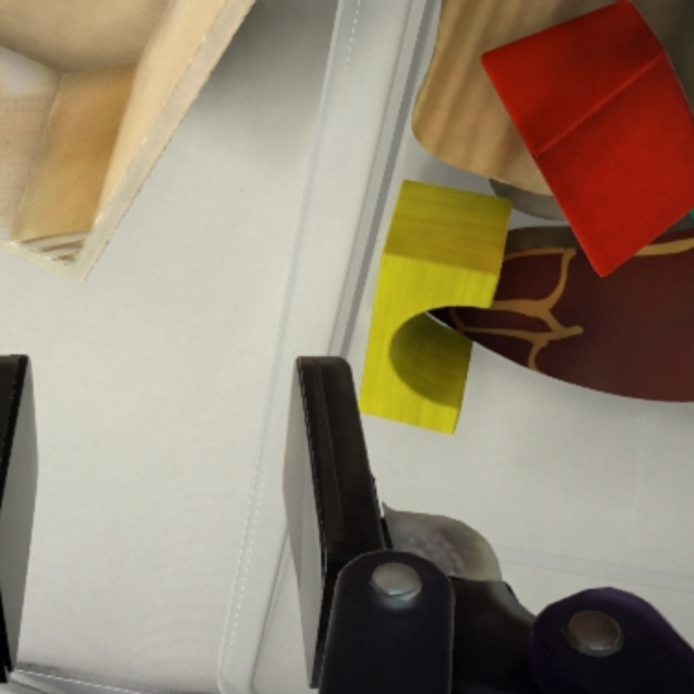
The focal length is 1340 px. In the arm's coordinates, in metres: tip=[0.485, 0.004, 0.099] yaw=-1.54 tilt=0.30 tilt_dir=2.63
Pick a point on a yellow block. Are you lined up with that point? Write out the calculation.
Yellow block: pixel (445, 259)
Where the gripper would land: (237, 4)
Gap right in the image ≈ 0.049 m
Gap up in the image ≈ -0.089 m
Image right, in the arm's axes = (cos(yaw), sin(yaw)) = (cos(-1.54), sin(-1.54)) = (0.031, -1.000)
Image up, in the arm's axes = (-sin(yaw), cos(yaw)) = (1.000, 0.031)
Move = gap right × image right + gap up × image up = 0.049 × (0.031, -1.000) + (-0.089) × (1.000, 0.031) = (-0.087, -0.052) m
Goal = tip + move = (0.485, 0.004) + (-0.087, -0.052) = (0.398, -0.048) m
Length of the move = √((-0.087)² + (-0.052)²) = 0.101 m
Lined up (within 0.02 m)? 0.101 ≥ 0.02, so no
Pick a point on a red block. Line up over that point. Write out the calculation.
Red block: pixel (621, 187)
Where the gripper would land: (237, 4)
Gap right in the image ≈ 0.079 m
Gap up in the image ≈ -0.046 m
Image right, in the arm's axes = (cos(yaw), sin(yaw)) = (cos(-1.54), sin(-1.54)) = (0.031, -1.000)
Image up, in the arm's axes = (-sin(yaw), cos(yaw)) = (1.000, 0.031)
Move = gap right × image right + gap up × image up = 0.079 × (0.031, -1.000) + (-0.046) × (1.000, 0.031) = (-0.044, -0.080) m
Goal = tip + move = (0.485, 0.004) + (-0.044, -0.080) = (0.441, -0.076) m
Length of the move = √((-0.044)² + (-0.080)²) = 0.091 m
Already lined up (within 0.02 m)? 0.091 ≥ 0.02, so no
